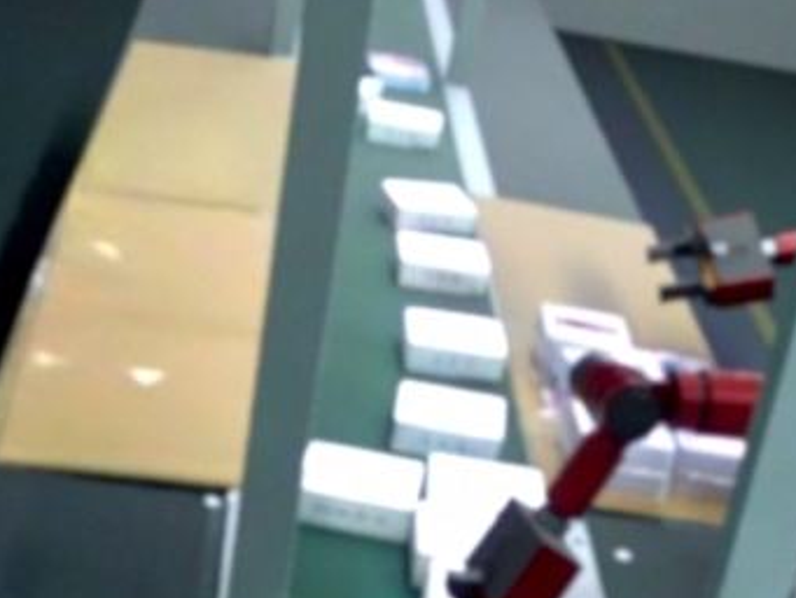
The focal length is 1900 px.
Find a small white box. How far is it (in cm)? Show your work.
Position in the image: (437, 421)
Edges: (396, 416), (501, 435)
Apparent span = √((501 - 396)² + (435 - 416)²) = 107 px
Physical span ≈ 13.0 cm
Distance = focal length × physical span / apparent span = 1900 × 13.0 / 107 = 230.8 cm
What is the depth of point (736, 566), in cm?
144.4
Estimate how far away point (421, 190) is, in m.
3.186
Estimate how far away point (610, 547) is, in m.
2.219
